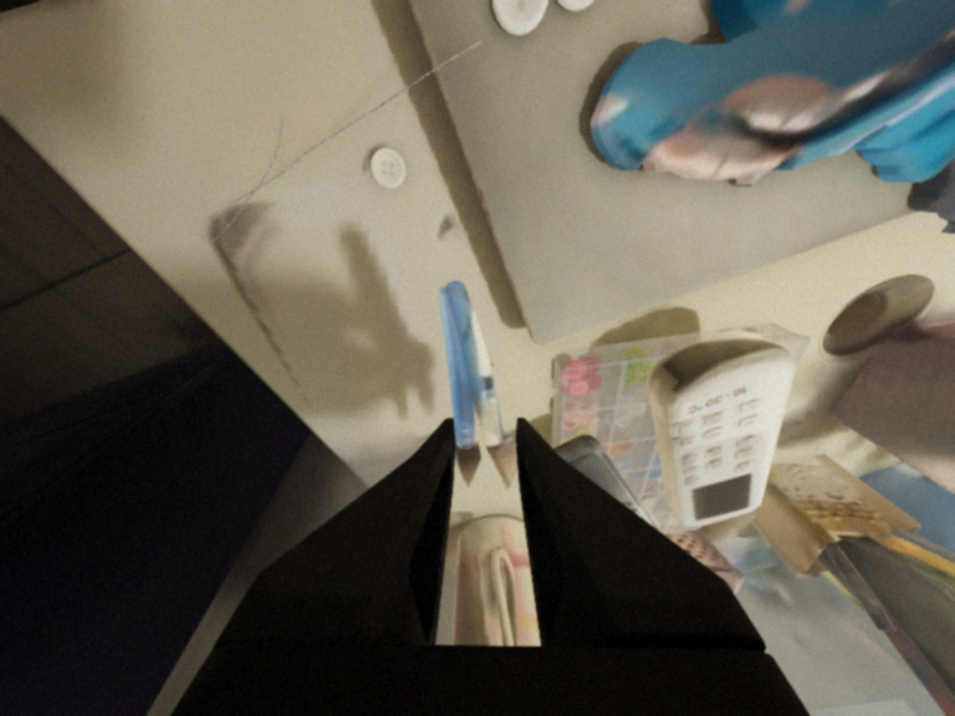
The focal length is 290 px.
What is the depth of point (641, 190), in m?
0.105
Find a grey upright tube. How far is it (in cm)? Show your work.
Location: (919, 594)
Edges: (895, 618), (937, 586)
Span in the image = √((937 − 895)² + (618 − 586)²) = 53 px
True span ≈ 3.1 cm
Distance from the camera = focal length × true span ÷ span in the image = 290 × 3.1 ÷ 53 = 17.0 cm
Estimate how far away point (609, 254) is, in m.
0.117
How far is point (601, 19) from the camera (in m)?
0.081
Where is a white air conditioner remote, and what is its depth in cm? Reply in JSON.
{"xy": [709, 402], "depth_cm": 13.0}
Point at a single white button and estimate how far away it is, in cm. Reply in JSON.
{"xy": [384, 163], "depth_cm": 11.1}
